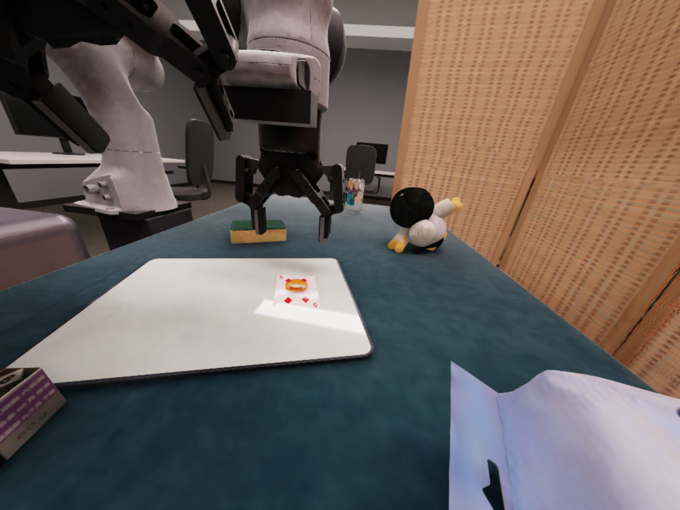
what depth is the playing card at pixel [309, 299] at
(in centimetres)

approx. 28.8 cm

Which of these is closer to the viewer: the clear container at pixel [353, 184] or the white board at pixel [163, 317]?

the white board

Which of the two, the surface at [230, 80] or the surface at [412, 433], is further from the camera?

the surface at [230, 80]

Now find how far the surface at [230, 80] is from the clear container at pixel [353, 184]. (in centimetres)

approx. 58.8 cm

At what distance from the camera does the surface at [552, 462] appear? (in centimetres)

approx. 8.5 cm

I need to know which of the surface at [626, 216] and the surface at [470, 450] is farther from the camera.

the surface at [626, 216]

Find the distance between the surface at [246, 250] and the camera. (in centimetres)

approx. 42.7 cm

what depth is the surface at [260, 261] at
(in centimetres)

approx. 37.7 cm

